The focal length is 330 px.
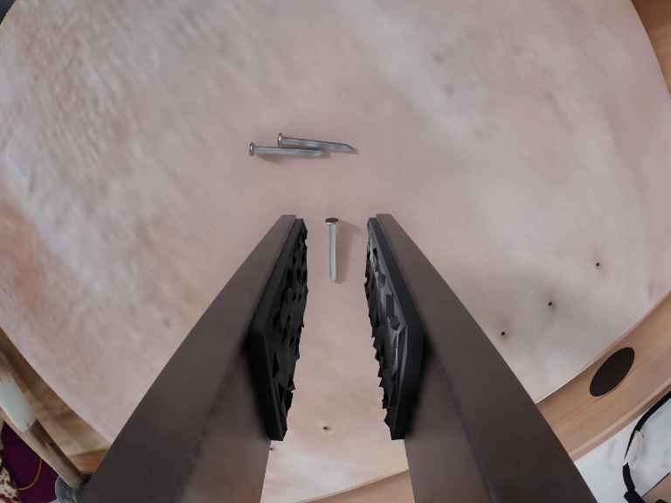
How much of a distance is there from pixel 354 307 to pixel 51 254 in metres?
0.141

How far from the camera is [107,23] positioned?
0.267 ft

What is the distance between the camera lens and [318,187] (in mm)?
106

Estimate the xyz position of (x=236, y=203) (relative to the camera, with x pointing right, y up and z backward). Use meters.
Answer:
(-0.034, 0.016, -0.108)

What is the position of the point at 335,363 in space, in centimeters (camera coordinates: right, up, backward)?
(0.0, -4.6, -13.1)

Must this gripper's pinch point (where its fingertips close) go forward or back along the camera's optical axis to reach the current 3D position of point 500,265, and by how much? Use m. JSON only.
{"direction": "forward", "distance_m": 0.026}

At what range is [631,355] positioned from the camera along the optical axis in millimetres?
157

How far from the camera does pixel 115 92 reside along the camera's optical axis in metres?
0.092

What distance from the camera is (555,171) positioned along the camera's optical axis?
0.102m

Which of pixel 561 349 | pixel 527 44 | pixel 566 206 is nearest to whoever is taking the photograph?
pixel 527 44

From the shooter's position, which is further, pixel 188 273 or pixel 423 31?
pixel 188 273

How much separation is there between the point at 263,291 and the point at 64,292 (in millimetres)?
143

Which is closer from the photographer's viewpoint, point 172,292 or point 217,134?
point 217,134

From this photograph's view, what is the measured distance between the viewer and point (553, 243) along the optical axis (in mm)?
112

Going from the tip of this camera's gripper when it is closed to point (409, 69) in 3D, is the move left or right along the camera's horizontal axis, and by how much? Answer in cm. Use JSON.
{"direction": "right", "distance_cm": 2.3}

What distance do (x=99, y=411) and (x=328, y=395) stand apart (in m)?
0.150

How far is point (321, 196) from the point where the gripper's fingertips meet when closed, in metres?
0.027

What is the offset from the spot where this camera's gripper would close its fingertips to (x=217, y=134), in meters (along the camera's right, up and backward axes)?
(-0.039, 0.040, -0.010)

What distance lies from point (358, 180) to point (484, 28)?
0.229 feet

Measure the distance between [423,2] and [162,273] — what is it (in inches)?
5.33

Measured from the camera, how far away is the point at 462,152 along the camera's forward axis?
0.331ft

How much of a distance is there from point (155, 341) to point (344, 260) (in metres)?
0.093

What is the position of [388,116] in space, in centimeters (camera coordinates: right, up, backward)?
(1.7, 4.3, -9.7)

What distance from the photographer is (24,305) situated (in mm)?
126

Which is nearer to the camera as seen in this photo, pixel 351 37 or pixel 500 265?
pixel 351 37

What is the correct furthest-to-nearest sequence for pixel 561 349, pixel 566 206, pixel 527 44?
pixel 561 349 → pixel 566 206 → pixel 527 44

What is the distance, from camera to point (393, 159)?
0.102 meters
